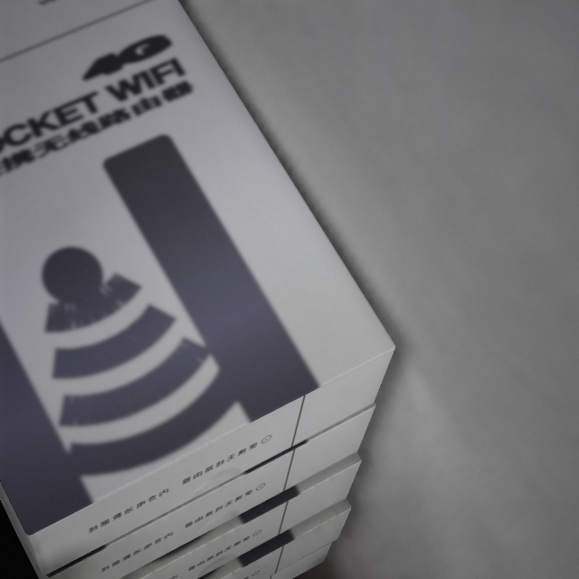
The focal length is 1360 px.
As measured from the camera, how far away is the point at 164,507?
304 millimetres

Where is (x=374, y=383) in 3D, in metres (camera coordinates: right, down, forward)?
(0.019, 0.021, 0.307)

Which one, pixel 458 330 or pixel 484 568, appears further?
pixel 484 568

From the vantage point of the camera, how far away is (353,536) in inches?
16.31

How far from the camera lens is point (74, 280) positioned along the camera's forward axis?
0.292m

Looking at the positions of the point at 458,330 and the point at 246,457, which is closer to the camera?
the point at 458,330

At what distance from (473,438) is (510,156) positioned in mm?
88

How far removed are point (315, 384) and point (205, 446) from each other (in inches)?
1.04

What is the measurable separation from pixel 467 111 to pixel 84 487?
0.368 ft

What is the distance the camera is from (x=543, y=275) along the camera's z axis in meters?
0.219

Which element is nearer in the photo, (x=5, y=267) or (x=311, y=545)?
(x=5, y=267)

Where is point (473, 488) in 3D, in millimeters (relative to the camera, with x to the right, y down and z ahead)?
(40, 43, 296)

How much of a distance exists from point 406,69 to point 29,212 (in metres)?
0.104

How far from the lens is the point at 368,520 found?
0.389 meters

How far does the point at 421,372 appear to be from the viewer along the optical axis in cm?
29.2

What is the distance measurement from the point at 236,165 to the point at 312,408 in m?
0.057

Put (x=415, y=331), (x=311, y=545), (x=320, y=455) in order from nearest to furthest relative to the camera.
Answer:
(x=415, y=331) → (x=320, y=455) → (x=311, y=545)

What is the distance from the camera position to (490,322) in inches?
9.70

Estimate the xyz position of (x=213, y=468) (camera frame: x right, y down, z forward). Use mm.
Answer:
(-16, 39, 298)

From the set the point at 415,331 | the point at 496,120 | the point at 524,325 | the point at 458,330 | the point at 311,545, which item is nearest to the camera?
the point at 496,120

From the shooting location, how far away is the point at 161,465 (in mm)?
276

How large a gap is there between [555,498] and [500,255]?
5.4cm

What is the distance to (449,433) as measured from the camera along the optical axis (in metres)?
0.294
